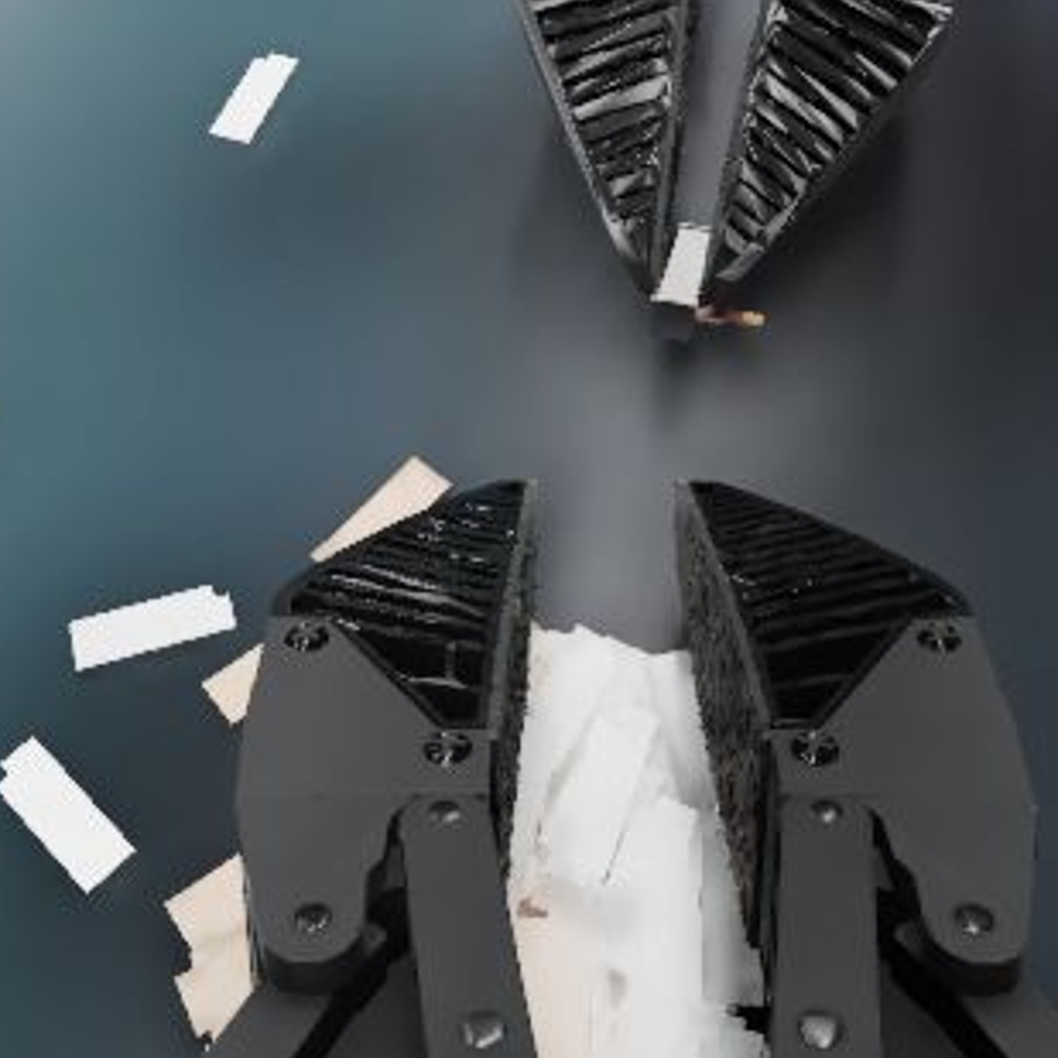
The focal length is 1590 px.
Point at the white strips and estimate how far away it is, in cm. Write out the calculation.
Pixel: (648, 871)
Edge pixels: (642, 995), (652, 808)
Size in the image = sqrt((652 - 642)^2 + (995 - 808)^2) = 187 px
Actual size ≈ 2.3 cm
Distance = focal length * actual size / size in the image = 1590 * 2.3 / 187 = 19.6 cm
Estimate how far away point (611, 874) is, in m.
0.207
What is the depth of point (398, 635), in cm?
16.9
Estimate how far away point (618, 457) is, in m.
0.252
